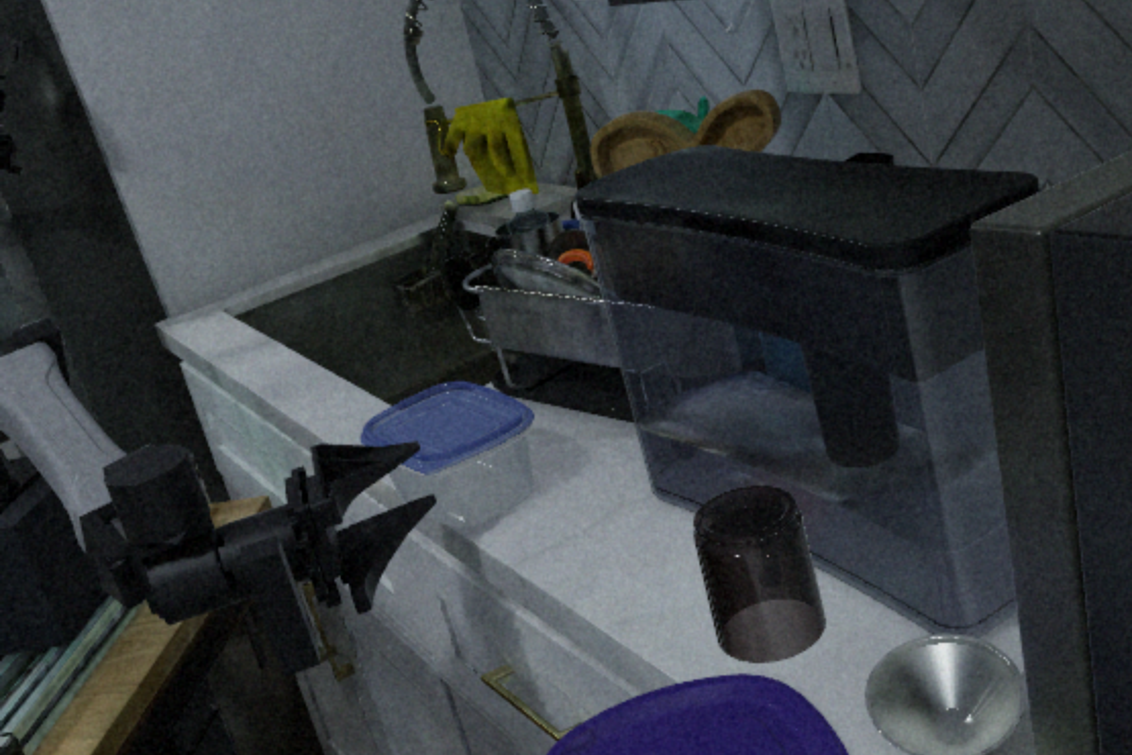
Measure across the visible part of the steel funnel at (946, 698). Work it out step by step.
Real span ≈ 8.7 cm
Edge pixels: (864, 698), (1025, 698)
Span in the image = 1025 - 864 = 161 px
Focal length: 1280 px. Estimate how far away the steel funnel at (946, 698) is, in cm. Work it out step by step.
Depth = focal length * real span / span in the image = 1280 * 8.7 / 161 = 69.2 cm
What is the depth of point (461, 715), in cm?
132.4
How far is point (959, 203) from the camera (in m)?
0.719
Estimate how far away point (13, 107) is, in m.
1.804
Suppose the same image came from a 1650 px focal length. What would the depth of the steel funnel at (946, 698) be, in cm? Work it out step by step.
Depth = focal length * real span / span in the image = 1650 * 8.7 / 161 = 89.2 cm
